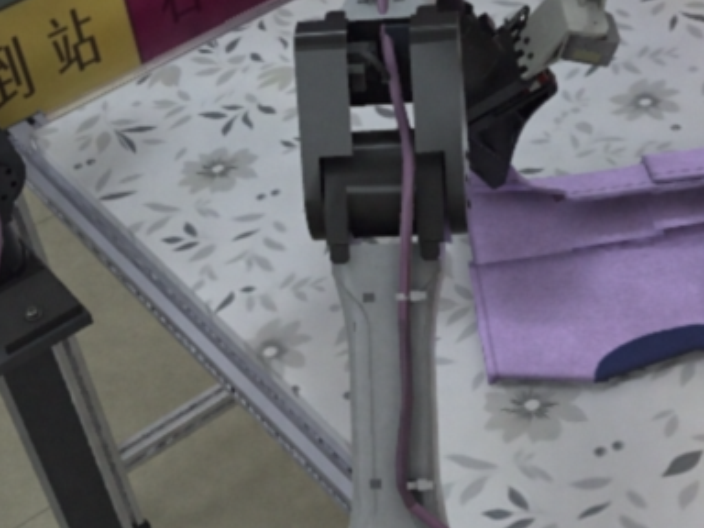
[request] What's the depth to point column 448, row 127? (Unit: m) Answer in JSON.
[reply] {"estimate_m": 0.749}
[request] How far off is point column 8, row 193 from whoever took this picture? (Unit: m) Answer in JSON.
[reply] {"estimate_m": 1.163}
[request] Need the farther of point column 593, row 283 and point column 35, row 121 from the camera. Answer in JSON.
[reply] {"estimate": "point column 35, row 121"}
